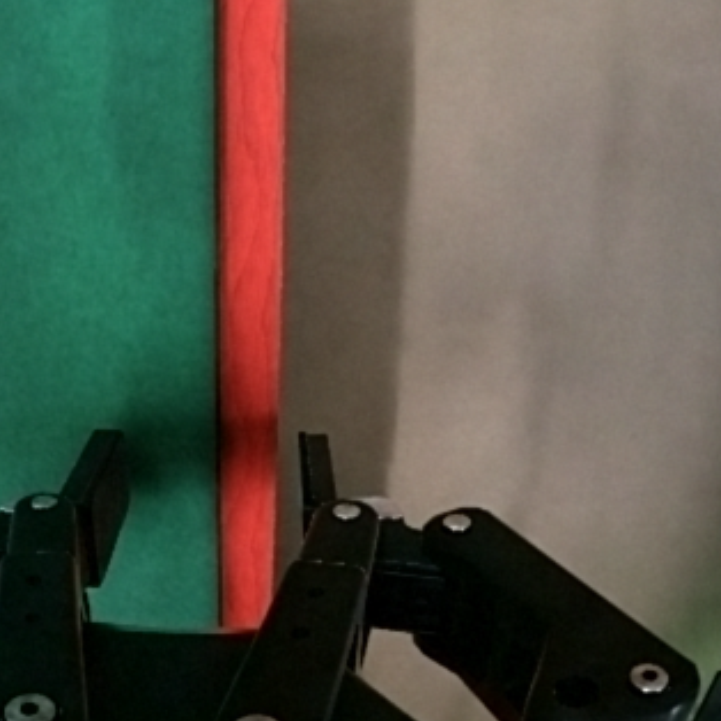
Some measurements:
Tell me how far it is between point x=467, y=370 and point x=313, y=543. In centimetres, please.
15.3 cm
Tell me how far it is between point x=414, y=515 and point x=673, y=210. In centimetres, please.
15.7 cm
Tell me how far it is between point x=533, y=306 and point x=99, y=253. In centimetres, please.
16.2 cm
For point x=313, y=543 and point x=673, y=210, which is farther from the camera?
Point x=673, y=210
